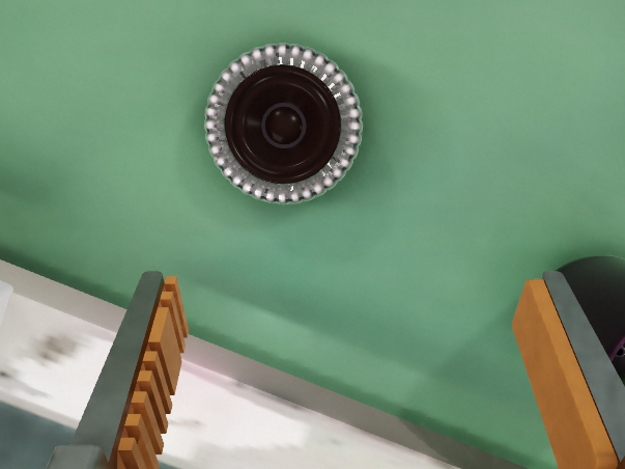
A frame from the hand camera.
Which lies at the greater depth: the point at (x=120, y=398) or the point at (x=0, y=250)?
the point at (x=0, y=250)
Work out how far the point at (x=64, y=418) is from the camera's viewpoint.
approximately 24.2 cm
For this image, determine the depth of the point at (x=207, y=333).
approximately 26.0 cm
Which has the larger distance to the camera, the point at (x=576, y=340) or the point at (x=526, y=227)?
the point at (x=526, y=227)
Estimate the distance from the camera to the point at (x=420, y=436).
approximately 25.4 cm
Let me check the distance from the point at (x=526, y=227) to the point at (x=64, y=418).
approximately 21.1 cm
